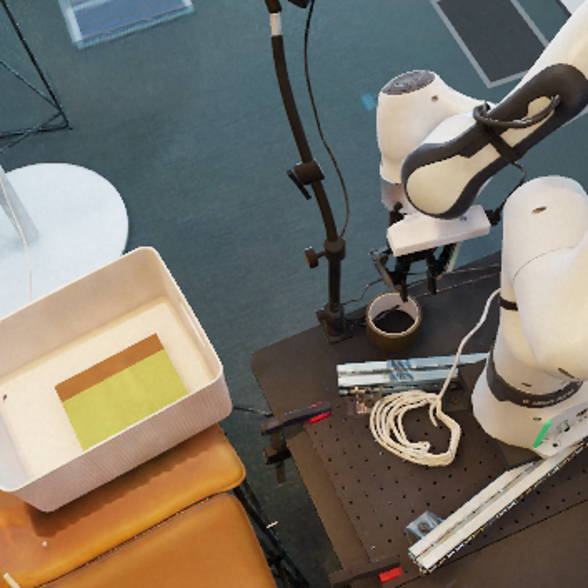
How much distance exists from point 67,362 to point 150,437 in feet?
0.900

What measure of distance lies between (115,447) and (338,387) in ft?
1.176

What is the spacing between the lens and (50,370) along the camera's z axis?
1.500m

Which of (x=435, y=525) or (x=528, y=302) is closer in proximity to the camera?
(x=528, y=302)

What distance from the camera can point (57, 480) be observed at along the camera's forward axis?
127.8 centimetres

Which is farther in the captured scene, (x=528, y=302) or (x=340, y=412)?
(x=340, y=412)

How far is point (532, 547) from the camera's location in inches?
48.01

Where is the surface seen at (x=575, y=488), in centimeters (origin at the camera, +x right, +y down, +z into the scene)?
(41.1, 28.6, 125.3)

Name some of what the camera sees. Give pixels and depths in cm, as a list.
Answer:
- white basket (127, 313): 153.6 cm
- white cable coil (453, 425): 130.6 cm

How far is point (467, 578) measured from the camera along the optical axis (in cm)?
120.3

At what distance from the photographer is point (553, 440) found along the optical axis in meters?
1.228

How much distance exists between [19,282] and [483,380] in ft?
5.482

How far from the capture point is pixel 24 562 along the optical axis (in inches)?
51.16

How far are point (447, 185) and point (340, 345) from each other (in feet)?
1.503

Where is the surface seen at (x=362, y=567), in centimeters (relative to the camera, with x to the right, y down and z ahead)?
(9.6, 38.4, 118.1)

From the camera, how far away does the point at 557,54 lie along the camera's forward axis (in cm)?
93.6

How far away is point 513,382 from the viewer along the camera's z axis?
112.6cm

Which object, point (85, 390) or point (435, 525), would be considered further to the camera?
point (85, 390)
